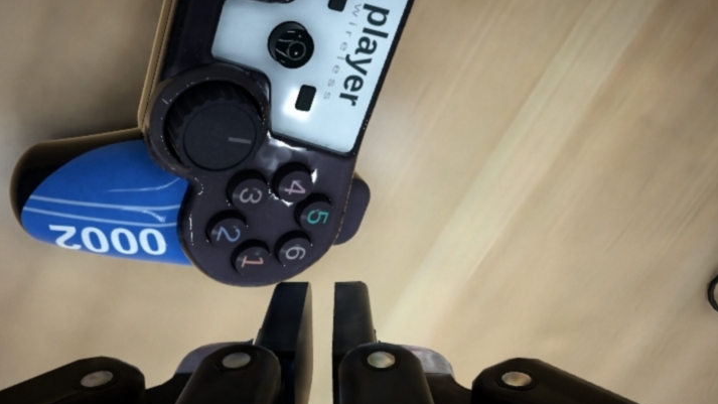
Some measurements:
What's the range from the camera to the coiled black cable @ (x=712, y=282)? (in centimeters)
35.1
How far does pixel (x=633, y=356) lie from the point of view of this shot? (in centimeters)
36.4
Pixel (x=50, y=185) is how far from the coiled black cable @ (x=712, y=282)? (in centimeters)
30.6
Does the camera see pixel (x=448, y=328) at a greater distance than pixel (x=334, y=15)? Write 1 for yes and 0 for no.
1
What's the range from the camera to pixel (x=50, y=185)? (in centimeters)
18.1
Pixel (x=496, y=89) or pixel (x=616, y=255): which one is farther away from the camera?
pixel (x=616, y=255)
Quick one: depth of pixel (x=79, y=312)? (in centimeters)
23.7
